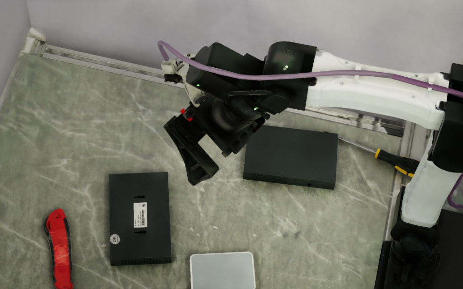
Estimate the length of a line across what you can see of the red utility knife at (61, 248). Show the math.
Actual size ≈ 3.4 cm
Edges: (50, 251), (71, 247)
Size in pixels = sqrt((71 - 50)^2 + (251 - 247)^2) = 21 px
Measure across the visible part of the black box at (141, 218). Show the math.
Actual size ≈ 10.0 cm
Edges: (109, 220), (169, 217)
Size in pixels = sqrt((169 - 109)^2 + (220 - 217)^2) = 60 px
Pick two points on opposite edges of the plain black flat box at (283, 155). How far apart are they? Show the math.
Actual size ≈ 15.9 cm
Edges: (245, 151), (336, 161)
Size in pixels = sqrt((336 - 245)^2 + (161 - 151)^2) = 92 px
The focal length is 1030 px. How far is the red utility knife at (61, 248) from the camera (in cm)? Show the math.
Depth = focal length * actual size / size in pixels = 1030 * 3.4 / 21 = 166.8 cm
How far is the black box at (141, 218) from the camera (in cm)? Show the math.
Depth = focal length * actual size / size in pixels = 1030 * 10.0 / 60 = 171.7 cm
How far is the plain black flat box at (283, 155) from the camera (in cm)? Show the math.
Depth = focal length * actual size / size in pixels = 1030 * 15.9 / 92 = 178.0 cm
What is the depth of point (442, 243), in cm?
172.3
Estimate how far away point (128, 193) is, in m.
1.73
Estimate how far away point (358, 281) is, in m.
1.70
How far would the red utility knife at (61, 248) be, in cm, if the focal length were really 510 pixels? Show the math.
Depth = focal length * actual size / size in pixels = 510 * 3.4 / 21 = 82.6 cm
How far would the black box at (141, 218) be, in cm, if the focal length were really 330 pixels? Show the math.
Depth = focal length * actual size / size in pixels = 330 * 10.0 / 60 = 55.0 cm
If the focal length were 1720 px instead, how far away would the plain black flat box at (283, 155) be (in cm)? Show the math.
Depth = focal length * actual size / size in pixels = 1720 * 15.9 / 92 = 297.3 cm
